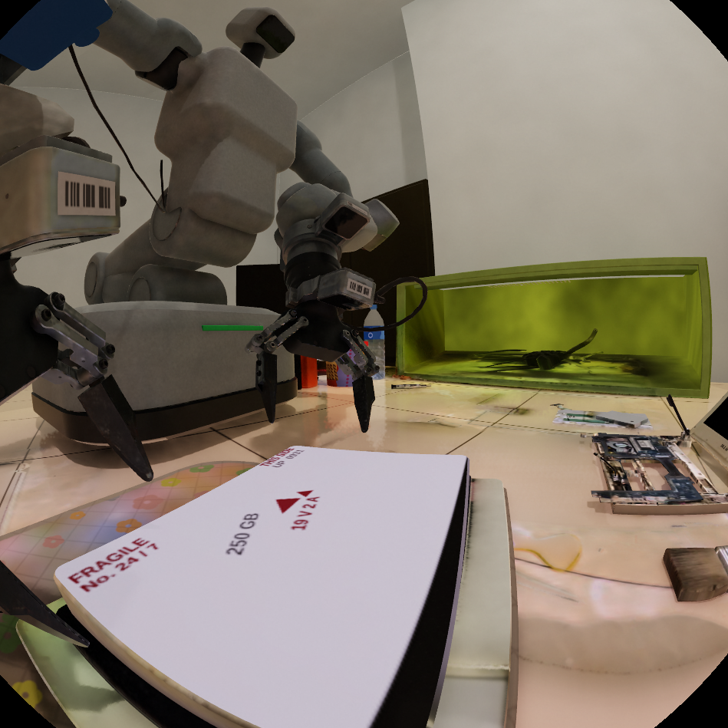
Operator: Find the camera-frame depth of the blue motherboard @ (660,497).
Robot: 22.5 cm.
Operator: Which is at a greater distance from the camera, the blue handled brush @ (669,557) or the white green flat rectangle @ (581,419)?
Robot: The white green flat rectangle.
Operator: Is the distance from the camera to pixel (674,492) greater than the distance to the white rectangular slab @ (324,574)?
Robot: Yep.
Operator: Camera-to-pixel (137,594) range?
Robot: 9.6 cm.
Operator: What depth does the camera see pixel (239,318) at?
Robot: 58.2 cm.
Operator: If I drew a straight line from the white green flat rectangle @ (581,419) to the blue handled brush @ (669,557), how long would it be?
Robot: 49.0 cm.
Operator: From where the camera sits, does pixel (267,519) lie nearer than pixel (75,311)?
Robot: Nope.
